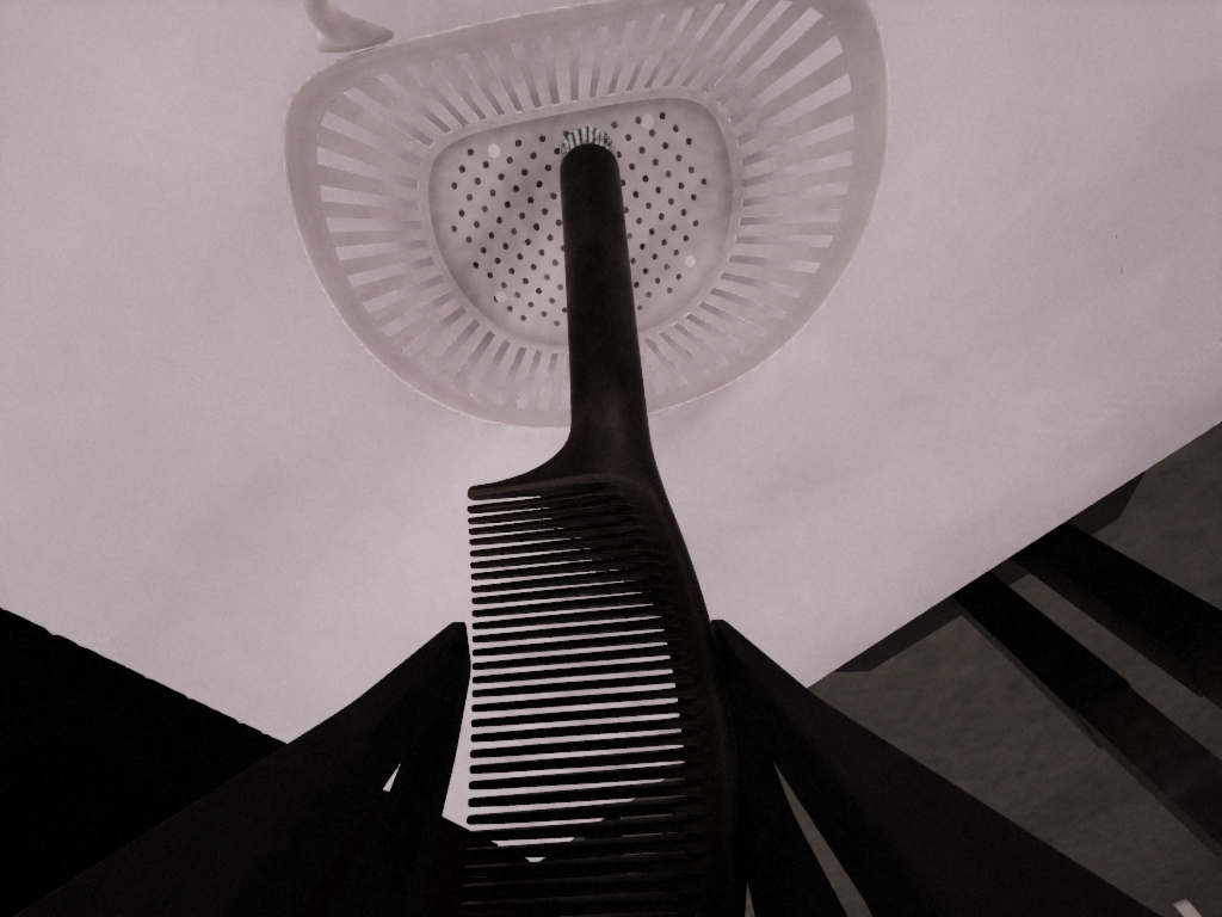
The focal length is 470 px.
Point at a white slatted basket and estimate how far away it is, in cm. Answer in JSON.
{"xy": [488, 141], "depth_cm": 17.9}
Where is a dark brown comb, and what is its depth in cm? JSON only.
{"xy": [602, 478], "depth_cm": 10.7}
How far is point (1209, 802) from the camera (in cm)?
34.5
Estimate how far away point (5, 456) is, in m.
0.219
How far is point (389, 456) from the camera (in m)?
0.233
